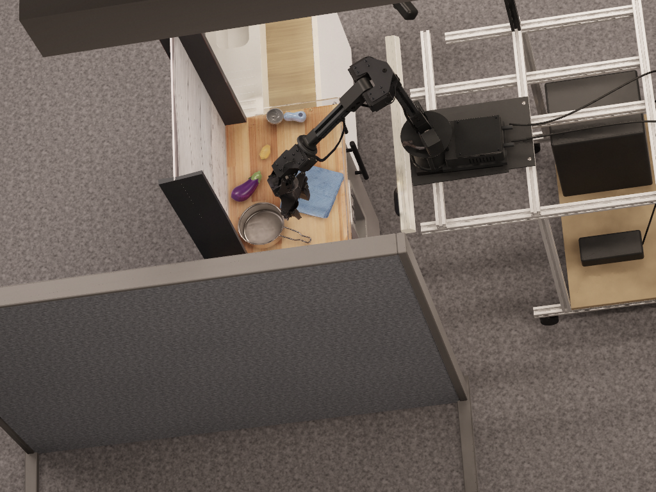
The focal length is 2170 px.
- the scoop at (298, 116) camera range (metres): 4.58
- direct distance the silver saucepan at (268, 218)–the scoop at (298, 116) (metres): 0.23
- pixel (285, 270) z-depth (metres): 4.20
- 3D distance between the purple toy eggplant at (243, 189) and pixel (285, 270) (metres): 0.38
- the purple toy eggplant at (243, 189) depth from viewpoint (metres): 4.54
